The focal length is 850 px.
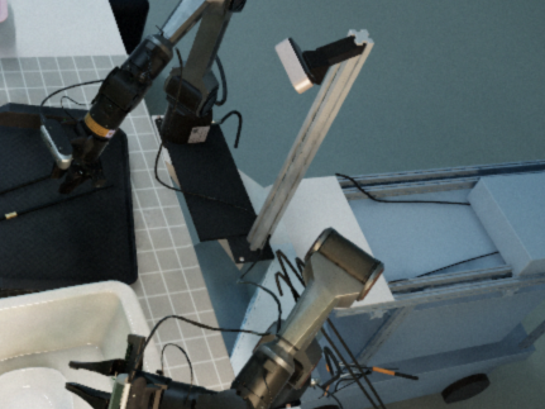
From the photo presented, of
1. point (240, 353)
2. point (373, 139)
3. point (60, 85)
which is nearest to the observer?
point (240, 353)

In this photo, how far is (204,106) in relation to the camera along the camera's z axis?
1.658 metres

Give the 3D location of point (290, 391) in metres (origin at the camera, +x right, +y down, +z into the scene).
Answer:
(0.029, 0.313, 1.430)

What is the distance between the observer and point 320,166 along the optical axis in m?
2.936

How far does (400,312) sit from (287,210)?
34.8cm

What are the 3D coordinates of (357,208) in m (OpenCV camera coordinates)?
(0.185, 0.008, 1.868)

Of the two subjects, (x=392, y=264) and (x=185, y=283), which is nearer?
(x=185, y=283)

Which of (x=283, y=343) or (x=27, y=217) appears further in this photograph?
(x=27, y=217)

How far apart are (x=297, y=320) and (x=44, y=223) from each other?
0.632 m

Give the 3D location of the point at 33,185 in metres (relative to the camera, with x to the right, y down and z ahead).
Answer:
(-0.449, -0.036, 1.580)

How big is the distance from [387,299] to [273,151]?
4.219 feet

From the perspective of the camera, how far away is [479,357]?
7.623 ft

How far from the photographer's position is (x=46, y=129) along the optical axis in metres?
1.385

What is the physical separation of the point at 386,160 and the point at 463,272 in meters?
1.276

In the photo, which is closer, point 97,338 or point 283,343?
point 283,343

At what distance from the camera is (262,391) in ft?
3.508

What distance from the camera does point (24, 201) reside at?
61.06 inches

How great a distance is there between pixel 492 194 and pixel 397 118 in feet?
4.388

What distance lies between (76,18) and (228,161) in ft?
1.647

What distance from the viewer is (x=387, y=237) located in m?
1.843

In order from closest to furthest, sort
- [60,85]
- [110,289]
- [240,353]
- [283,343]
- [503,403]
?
[283,343], [110,289], [240,353], [60,85], [503,403]

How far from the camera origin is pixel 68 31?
6.144 ft

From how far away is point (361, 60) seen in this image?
128.6cm
